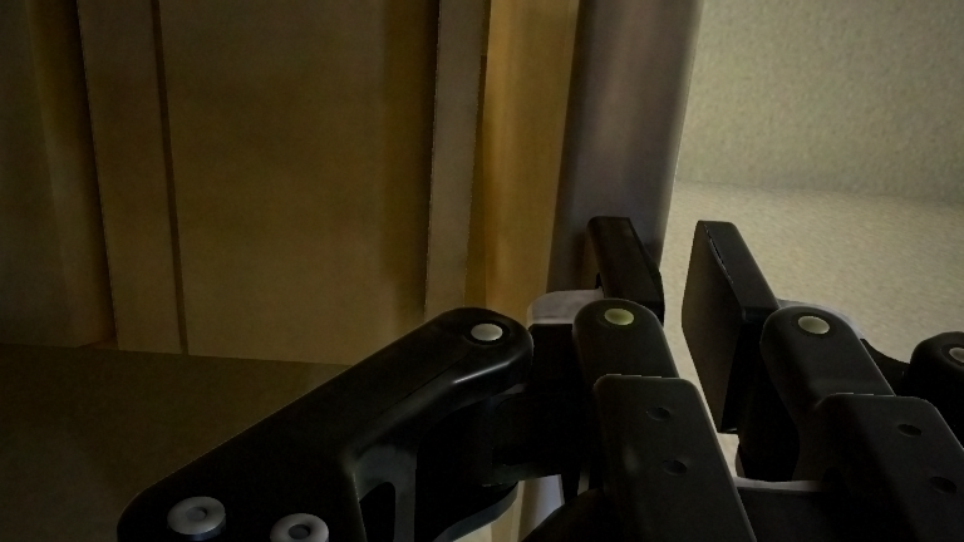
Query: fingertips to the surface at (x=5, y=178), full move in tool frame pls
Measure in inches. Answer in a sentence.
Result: It's 9.8 in to the left, 3.0 in down and 9.4 in forward in the gripper's frame.
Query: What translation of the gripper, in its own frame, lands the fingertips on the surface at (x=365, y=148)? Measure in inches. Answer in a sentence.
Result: Shift 3.4 in to the left, 2.4 in down and 9.4 in forward.
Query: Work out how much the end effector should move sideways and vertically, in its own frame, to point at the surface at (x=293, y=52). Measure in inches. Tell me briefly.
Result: Move 4.5 in to the left and 0.7 in down.
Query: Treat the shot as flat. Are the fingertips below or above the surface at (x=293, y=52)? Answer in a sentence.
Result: The fingertips appear below the surface at (x=293, y=52) in the shot.
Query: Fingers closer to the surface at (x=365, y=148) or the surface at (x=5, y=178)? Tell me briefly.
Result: The nearer one: the surface at (x=365, y=148).
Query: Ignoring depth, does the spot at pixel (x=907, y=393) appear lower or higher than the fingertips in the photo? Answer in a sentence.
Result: In the photo, the spot at pixel (x=907, y=393) appears lower than the fingertips.
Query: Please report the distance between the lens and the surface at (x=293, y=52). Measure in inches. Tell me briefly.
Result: 15.7 in, roughly.
